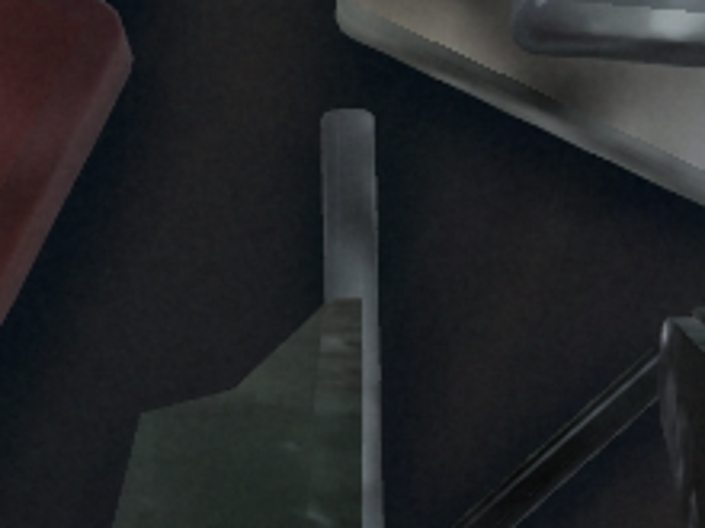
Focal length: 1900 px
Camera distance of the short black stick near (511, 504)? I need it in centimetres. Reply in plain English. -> From the viewpoint of this photo, the short black stick near (511, 504) is 23.3 centimetres away.
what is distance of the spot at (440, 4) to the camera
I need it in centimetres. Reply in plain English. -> The depth of the spot at (440, 4) is 23.1 centimetres.
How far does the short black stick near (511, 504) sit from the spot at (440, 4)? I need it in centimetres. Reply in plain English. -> The vector from the spot at (440, 4) to the short black stick near (511, 504) has a length of 6.1 centimetres.
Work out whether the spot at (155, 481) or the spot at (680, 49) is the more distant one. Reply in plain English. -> Of the spot at (155, 481) and the spot at (680, 49), the one with the larger depth is the spot at (680, 49).
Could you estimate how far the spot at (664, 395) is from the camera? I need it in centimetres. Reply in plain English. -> Seen from the camera, the spot at (664, 395) lies at a depth of 13.8 centimetres.
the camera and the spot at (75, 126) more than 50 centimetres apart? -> No.
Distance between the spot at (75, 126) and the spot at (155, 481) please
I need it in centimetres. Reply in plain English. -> Straight-line distance, the spot at (75, 126) to the spot at (155, 481): 12.7 centimetres.
